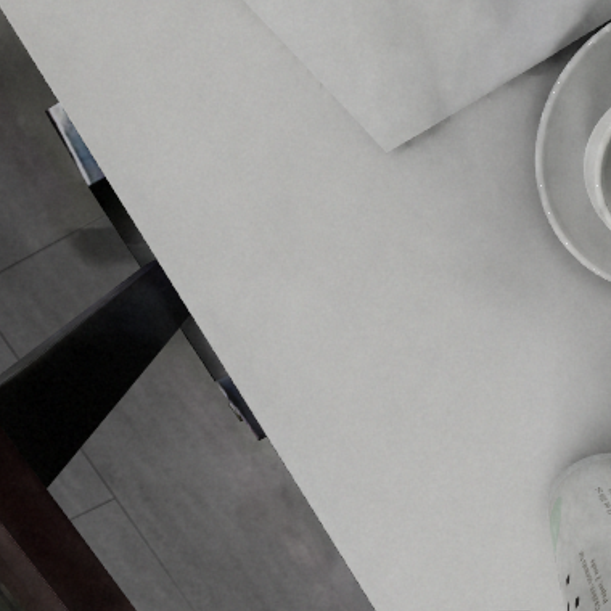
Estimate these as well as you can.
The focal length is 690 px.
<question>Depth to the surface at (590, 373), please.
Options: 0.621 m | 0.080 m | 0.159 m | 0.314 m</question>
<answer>0.314 m</answer>
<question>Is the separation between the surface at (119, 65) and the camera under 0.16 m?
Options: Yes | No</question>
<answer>No</answer>
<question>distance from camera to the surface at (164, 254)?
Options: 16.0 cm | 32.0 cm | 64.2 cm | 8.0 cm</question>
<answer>32.0 cm</answer>
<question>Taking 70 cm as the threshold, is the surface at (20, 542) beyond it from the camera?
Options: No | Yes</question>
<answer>No</answer>
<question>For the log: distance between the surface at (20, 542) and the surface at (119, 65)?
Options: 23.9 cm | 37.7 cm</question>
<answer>37.7 cm</answer>
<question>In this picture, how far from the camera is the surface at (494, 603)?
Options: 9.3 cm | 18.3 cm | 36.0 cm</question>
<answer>36.0 cm</answer>
